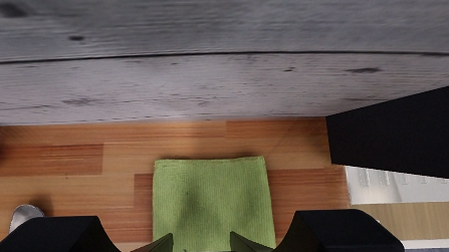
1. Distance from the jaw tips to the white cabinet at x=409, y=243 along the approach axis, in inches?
approximately 3.4 inches
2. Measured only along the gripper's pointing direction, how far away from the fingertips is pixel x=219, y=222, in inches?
approximately 0.5 inches
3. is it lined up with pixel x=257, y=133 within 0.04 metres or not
no
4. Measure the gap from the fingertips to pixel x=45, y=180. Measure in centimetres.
approximately 15.5 centimetres
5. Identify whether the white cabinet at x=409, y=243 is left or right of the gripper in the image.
right
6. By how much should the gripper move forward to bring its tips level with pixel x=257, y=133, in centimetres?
approximately 5.4 centimetres
